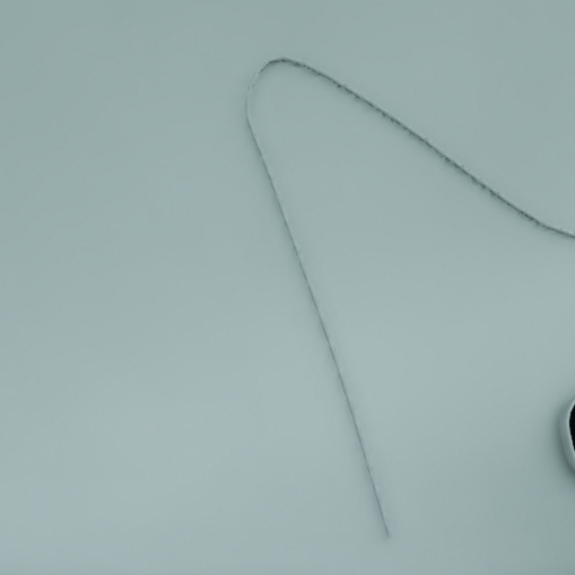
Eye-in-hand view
how far is the spot at pixel (502, 266) from the spot at pixel (226, 566) in real life
Give it in centimeters. Roughly is fine. Just the number. 22
farther from camera: the spot at pixel (502, 266) or the spot at pixel (462, 537)? spot at pixel (502, 266)
what depth is the spot at pixel (276, 563) at
Give it in centimeters. Roughly is fine. Just the number. 33
In this photo, does the spot at pixel (59, 304) lie less than 20 centimeters from the point the shot was taken from? Nope.
Let me check the distance from the spot at pixel (276, 563) to the spot at pixel (430, 494). Give it in centimeters. Roughly is fine. Just the number. 9
From where this photo was taken, how far away is the spot at pixel (430, 494), in centimeters? Roughly is fine. Just the number. 35
